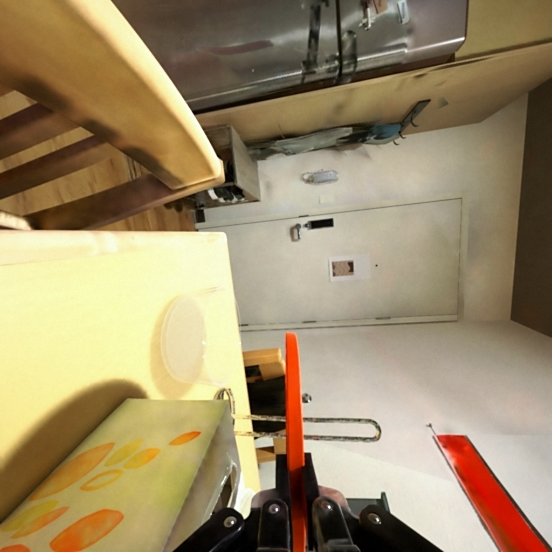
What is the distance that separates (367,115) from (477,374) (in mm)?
1624

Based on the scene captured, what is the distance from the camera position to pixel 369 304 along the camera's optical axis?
6.470ft

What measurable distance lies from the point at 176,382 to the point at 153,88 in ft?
1.143

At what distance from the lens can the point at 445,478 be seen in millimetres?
799

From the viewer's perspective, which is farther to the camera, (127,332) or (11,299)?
(127,332)

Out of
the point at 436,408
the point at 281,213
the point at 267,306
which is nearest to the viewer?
the point at 436,408

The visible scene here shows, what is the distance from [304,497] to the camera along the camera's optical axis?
11.5cm

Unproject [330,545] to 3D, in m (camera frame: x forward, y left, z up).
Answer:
(0.082, -0.019, -0.096)

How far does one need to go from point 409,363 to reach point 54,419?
1708 mm

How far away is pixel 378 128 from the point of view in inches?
53.90

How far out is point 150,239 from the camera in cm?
31.2

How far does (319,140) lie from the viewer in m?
1.426

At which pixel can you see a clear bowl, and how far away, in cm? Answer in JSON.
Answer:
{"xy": [189, 331], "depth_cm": 29.4}

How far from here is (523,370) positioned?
1290 mm

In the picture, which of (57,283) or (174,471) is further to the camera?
(57,283)

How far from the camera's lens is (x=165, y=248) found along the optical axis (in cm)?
34.0

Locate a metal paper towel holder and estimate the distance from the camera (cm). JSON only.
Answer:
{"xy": [353, 439], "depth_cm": 42.4}

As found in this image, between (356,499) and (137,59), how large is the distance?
0.887 m

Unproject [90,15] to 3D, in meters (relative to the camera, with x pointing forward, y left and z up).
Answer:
(0.123, 0.099, 0.140)
